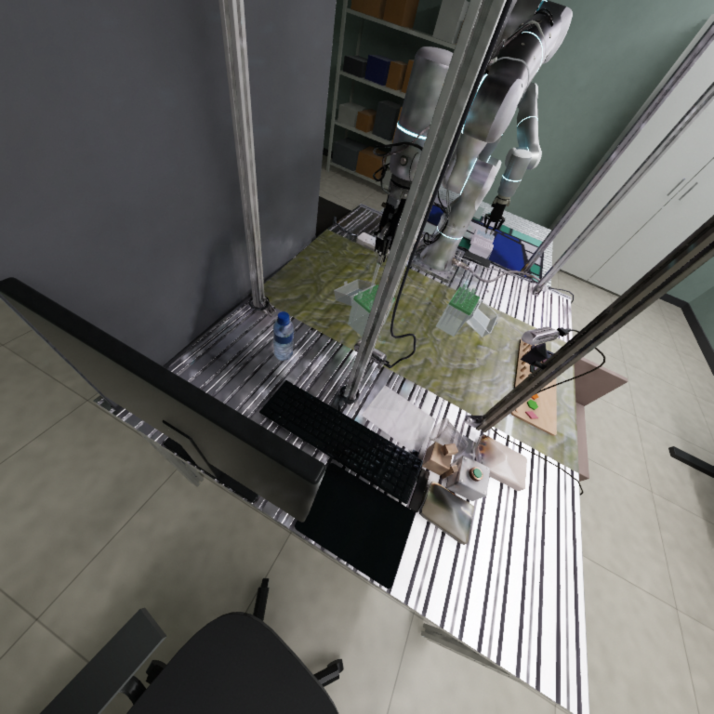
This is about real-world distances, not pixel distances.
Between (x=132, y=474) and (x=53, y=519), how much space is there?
27.1cm

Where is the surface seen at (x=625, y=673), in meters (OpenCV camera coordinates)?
(1.121, 1.323, 1.176)

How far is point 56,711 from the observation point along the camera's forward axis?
452 mm

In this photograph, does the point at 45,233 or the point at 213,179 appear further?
the point at 213,179

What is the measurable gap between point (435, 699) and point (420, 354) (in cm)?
125.5

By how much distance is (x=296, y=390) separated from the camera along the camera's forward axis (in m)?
0.797

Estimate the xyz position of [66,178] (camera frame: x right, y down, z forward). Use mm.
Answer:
(-431, -264, 418)

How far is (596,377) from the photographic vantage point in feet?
5.013

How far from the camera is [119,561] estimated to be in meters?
1.077

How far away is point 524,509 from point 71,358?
3.421ft

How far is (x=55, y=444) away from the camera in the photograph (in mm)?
1262

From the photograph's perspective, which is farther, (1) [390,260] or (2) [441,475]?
(2) [441,475]

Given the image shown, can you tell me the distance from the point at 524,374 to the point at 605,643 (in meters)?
1.298

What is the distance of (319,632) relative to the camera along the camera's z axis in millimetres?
1068

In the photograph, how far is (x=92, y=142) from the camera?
42.7 centimetres

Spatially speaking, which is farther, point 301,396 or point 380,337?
point 380,337

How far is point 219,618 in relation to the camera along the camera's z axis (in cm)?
70.2

